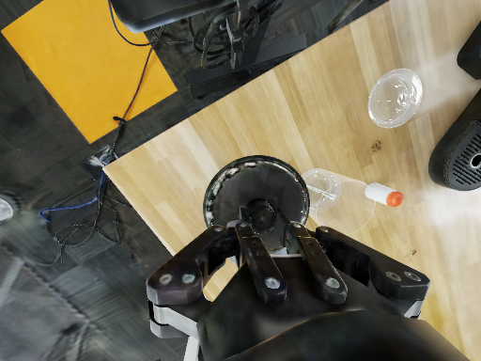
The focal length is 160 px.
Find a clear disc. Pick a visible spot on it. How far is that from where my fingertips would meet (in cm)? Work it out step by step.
Where the fingertips would meet: at (259, 216), depth ≈ 17.2 cm
Clear disc: at (390, 95), depth ≈ 27.4 cm
Ahead = object depth - fingertip depth = 27.4 - 17.2 = 10.2 cm
Right of the fingertips ≈ 23.1 cm
Down from the fingertips ≈ -18.0 cm
Total distance = √(ahead² + right² + down²) = √(10.2² + 23.1² + (-18.0)²) = 31.0 cm
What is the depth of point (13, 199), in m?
1.022
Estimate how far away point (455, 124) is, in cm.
30.4
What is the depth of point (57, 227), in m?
1.088
